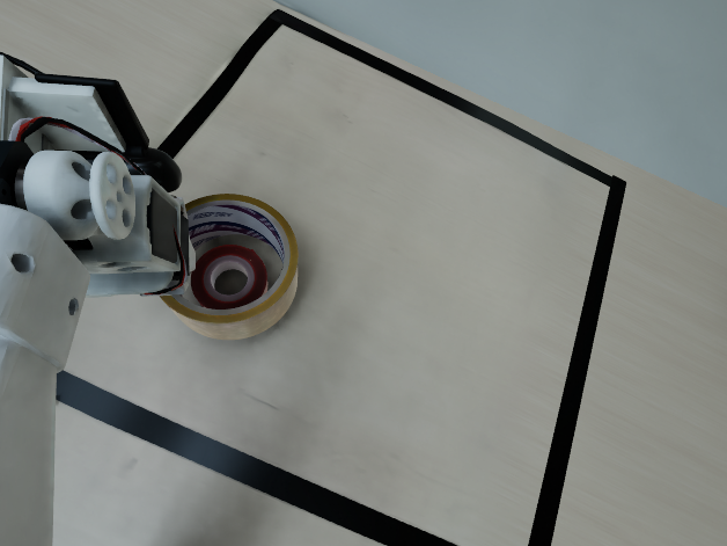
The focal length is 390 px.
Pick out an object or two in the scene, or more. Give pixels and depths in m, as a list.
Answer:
- large yellow tape roll [202,218]: 0.275 m

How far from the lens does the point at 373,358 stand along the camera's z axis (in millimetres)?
316

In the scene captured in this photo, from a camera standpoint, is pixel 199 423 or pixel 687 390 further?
pixel 687 390

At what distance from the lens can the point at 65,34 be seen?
1.185 feet

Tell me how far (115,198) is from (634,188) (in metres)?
0.501

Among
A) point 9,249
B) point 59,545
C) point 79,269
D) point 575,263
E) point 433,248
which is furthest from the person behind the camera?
point 575,263

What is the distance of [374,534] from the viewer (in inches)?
10.79

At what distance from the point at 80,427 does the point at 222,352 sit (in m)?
0.101

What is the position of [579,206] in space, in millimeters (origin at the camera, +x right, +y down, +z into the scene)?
(227, -69, 412)

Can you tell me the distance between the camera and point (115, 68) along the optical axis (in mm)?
359

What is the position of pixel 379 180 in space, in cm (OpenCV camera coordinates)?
(1.5, -8.9, 37.4)

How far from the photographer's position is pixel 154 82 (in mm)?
362

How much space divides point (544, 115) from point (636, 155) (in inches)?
4.67

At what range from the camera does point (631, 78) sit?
505 millimetres

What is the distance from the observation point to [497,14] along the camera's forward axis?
0.496 m

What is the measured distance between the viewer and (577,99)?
1.547ft

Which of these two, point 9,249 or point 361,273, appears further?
point 361,273

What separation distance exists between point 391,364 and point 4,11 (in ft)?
1.560
